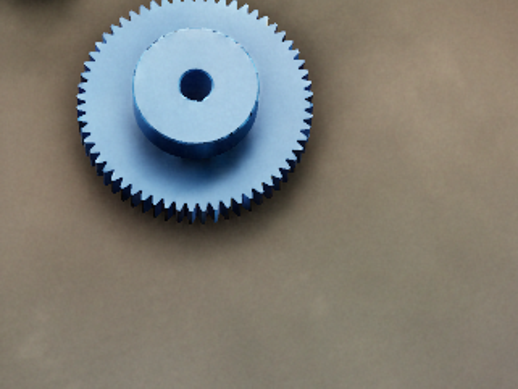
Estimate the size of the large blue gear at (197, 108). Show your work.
True size ~ 6.2 cm
Opposite edges: (77, 108), (312, 108)
Size in the image = 312 - 77 = 235 px
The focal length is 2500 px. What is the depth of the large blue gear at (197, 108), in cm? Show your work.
Distance from the camera = focal length * true size / size in the image = 2500 * 6.2 / 235 = 66.0 cm
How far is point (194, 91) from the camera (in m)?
0.669
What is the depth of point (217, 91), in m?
0.654
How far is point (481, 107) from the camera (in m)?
0.682
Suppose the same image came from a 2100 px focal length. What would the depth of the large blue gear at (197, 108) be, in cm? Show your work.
Distance from the camera = focal length * true size / size in the image = 2100 * 6.2 / 235 = 55.4 cm
